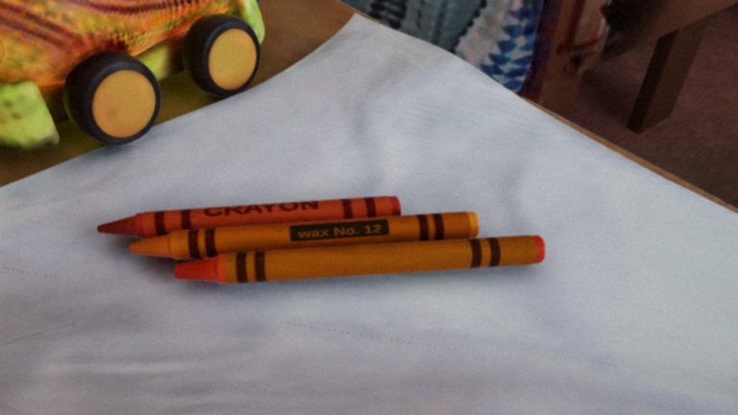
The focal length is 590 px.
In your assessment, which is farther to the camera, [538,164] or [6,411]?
[538,164]

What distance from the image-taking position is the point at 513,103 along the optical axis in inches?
7.79

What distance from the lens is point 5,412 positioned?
82mm

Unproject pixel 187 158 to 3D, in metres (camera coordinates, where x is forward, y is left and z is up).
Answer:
(0.181, 0.056, 0.015)

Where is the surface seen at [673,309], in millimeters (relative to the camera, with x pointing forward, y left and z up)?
(140, -73, -24)

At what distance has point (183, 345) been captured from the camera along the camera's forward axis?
0.387 feet

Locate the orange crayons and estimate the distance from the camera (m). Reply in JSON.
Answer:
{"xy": [405, 254], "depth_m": 0.138}

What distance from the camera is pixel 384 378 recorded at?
4.27 inches

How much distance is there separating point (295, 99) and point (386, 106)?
0.03m

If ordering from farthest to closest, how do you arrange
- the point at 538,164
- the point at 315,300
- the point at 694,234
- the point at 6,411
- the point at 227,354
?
the point at 538,164 → the point at 694,234 → the point at 315,300 → the point at 227,354 → the point at 6,411

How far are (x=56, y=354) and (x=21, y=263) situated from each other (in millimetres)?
46

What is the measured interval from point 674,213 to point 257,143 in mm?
126

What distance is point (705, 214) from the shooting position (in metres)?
0.17

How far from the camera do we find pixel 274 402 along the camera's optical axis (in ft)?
0.30

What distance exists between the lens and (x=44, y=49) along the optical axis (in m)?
0.16

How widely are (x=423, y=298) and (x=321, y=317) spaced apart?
2.5 cm

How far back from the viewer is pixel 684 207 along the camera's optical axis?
0.550 ft

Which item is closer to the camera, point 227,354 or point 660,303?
point 227,354
